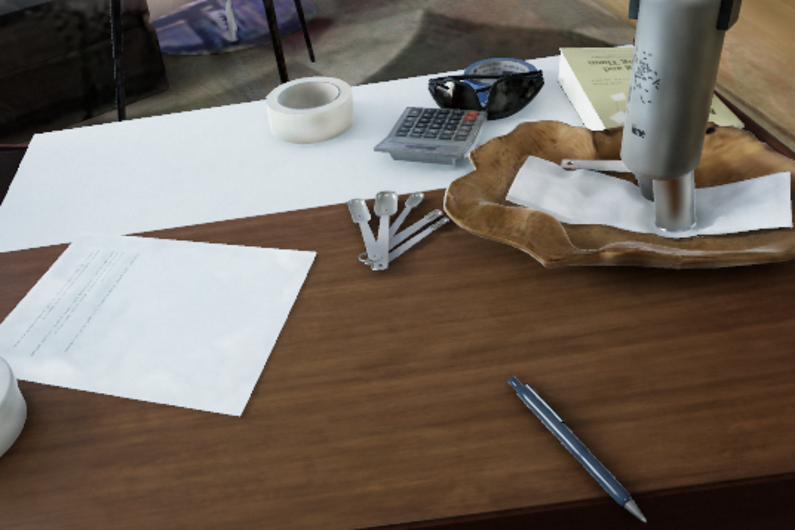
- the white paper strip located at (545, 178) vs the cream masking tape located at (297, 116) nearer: The white paper strip
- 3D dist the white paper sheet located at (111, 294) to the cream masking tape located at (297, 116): 328 millimeters
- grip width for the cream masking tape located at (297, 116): 108 millimeters
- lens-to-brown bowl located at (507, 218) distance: 666 millimeters
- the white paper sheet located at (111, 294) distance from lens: 741 millimeters
